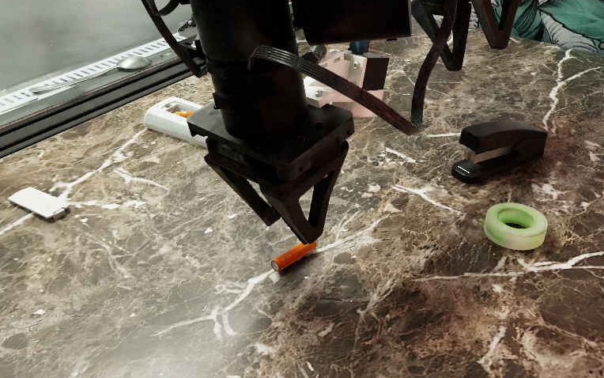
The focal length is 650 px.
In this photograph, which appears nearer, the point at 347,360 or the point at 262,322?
the point at 347,360

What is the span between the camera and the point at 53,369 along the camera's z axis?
1.370 ft

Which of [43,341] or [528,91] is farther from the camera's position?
[528,91]

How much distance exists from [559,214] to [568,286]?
0.322 ft

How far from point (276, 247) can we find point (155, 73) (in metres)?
0.418

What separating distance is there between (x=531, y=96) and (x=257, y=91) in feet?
1.641

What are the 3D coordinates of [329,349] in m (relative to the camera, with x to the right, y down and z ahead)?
(0.018, 0.108, 0.435)

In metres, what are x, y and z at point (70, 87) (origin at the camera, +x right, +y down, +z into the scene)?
(-0.286, -0.125, 0.791)

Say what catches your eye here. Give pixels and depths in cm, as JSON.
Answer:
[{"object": "silver spoon", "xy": [135, 62], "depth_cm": 83.6}, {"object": "green tape roll", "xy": [493, 214], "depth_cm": 54.4}, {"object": "black stapler", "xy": [488, 147], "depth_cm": 59.8}]

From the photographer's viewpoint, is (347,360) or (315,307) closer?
(347,360)

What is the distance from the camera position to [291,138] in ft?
1.327

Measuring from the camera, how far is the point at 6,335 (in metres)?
0.442

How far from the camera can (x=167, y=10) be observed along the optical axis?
388 mm

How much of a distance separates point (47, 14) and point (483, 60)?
27.00 inches

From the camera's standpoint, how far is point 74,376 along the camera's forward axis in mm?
413

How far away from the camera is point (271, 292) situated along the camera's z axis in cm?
48.2

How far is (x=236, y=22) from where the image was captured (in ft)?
1.176

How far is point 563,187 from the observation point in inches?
23.96
